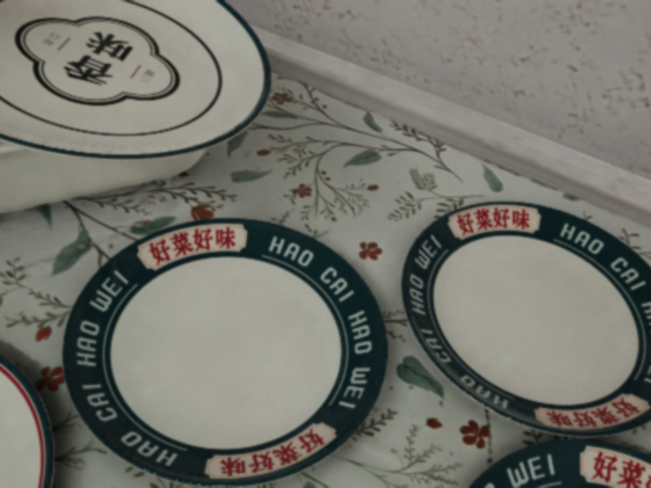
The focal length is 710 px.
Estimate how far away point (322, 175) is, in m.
0.523
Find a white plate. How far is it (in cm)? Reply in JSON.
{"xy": [212, 313], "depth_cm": 42.1}
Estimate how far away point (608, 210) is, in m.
0.533
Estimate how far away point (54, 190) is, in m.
0.450
